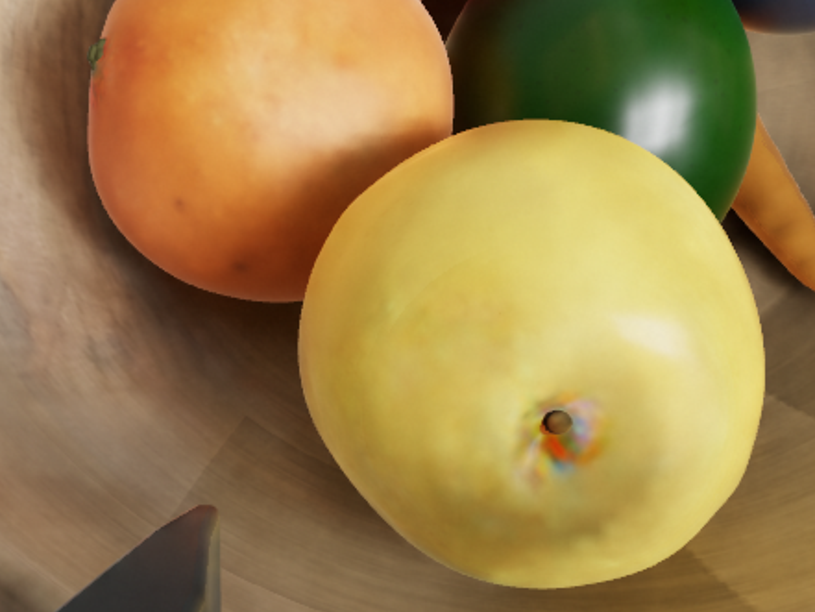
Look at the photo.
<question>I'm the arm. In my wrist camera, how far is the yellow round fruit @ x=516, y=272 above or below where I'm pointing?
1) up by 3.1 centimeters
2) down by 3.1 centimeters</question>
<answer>1)</answer>
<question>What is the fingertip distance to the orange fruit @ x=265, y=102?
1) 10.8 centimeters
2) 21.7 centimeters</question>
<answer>1)</answer>
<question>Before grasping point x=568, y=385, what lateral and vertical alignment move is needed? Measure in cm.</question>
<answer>right by 0.6 centimeters, up by 1.5 centimeters</answer>
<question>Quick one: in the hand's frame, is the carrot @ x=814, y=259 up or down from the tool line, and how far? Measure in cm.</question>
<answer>up by 1.8 centimeters</answer>
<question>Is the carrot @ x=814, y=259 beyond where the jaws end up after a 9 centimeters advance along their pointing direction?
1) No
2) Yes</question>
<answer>2)</answer>
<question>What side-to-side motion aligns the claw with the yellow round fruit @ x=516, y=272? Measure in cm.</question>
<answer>left by 0.2 centimeters</answer>
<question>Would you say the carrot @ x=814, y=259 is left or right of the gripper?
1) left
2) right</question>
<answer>2)</answer>
